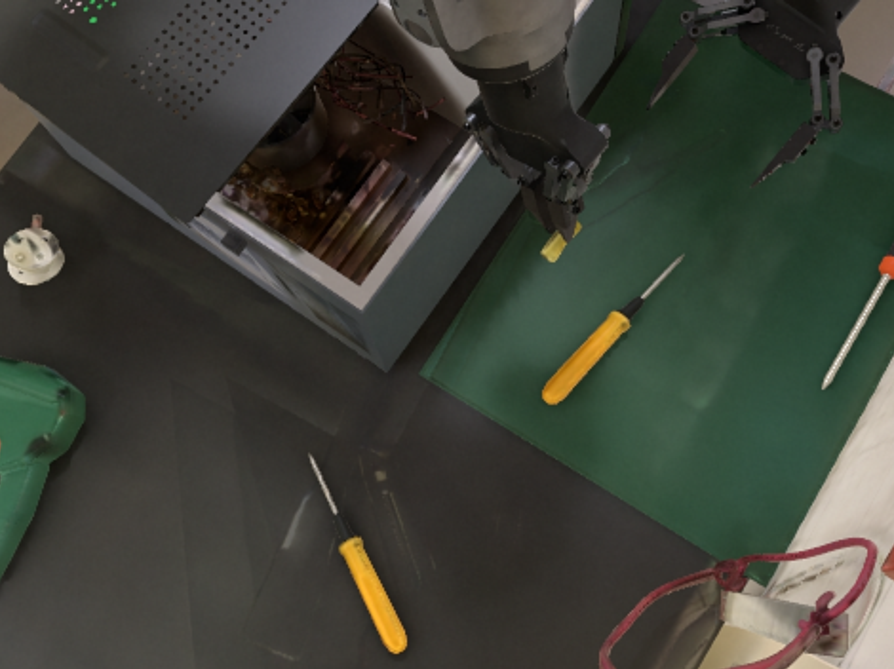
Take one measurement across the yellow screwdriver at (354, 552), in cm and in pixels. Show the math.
True size ≈ 17.0 cm
Edge pixels: (310, 460), (401, 651)
Size in the image = √((401 - 310)² + (651 - 460)²) = 212 px
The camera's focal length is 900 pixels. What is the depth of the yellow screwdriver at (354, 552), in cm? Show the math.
Distance from the camera = focal length × true size / size in the image = 900 × 17.0 / 212 = 72.2 cm
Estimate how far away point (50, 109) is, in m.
0.68
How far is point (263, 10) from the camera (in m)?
0.69
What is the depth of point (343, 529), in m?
0.73
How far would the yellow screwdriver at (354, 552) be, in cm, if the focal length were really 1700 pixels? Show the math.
Distance from the camera = focal length × true size / size in the image = 1700 × 17.0 / 212 = 136.3 cm
